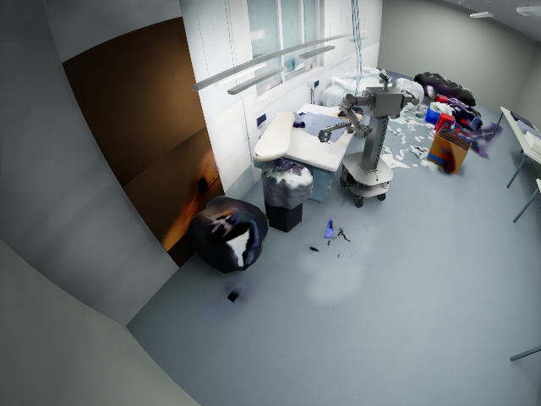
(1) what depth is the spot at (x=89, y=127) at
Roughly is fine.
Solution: Roughly 3 feet from the viewpoint.
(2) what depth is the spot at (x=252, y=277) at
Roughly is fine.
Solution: Roughly 7 feet from the viewpoint.
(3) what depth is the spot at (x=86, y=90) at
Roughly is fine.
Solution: Roughly 3 feet from the viewpoint.
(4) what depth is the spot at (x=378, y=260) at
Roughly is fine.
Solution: Roughly 7 feet from the viewpoint.
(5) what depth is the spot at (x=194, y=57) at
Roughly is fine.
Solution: Roughly 5 feet from the viewpoint.
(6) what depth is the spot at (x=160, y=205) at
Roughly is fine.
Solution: Roughly 6 feet from the viewpoint.
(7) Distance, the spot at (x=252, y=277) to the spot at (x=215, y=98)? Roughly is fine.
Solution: Close to 5 feet.
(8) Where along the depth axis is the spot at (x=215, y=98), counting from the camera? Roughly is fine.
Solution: I'd say 6 feet.
